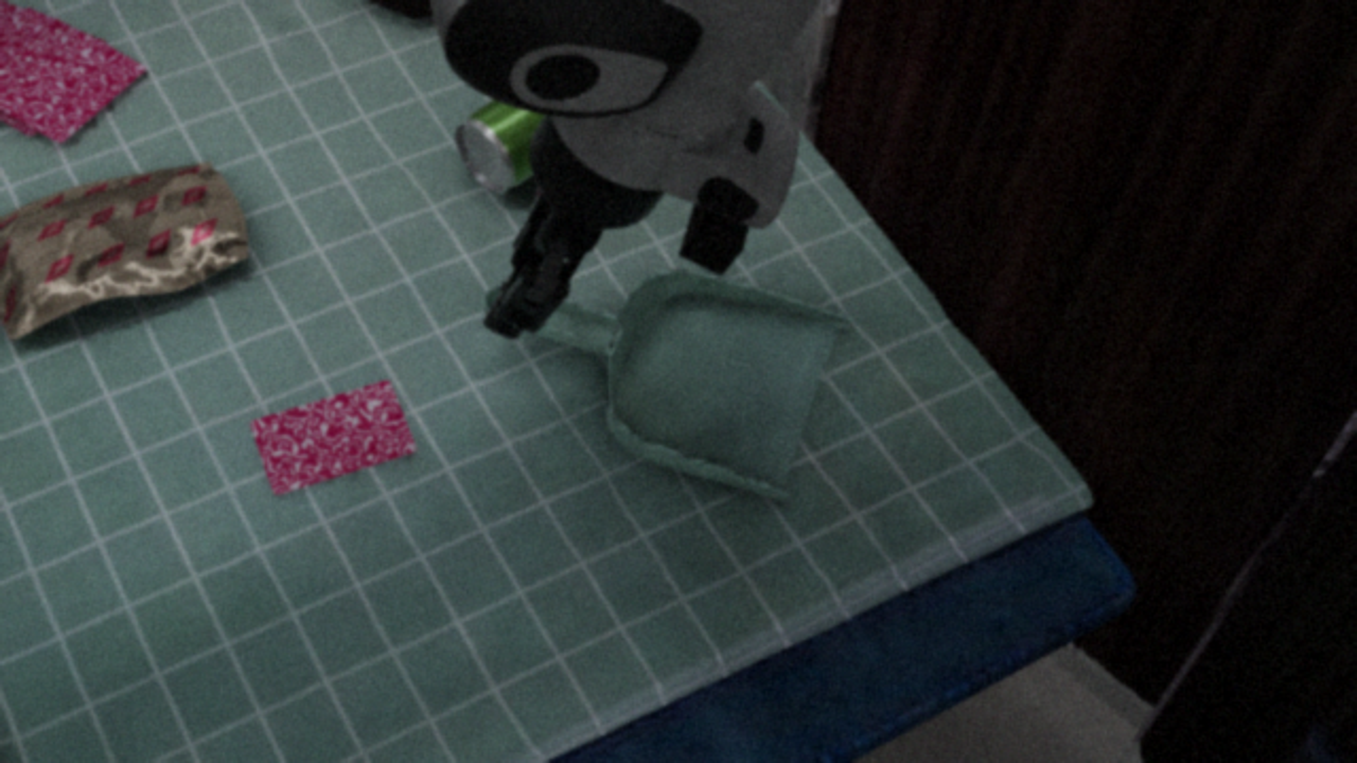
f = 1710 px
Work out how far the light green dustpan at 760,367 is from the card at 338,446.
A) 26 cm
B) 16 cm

A) 26 cm

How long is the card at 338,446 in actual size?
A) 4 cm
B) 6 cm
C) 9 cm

C) 9 cm

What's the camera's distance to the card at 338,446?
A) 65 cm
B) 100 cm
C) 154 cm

B) 100 cm

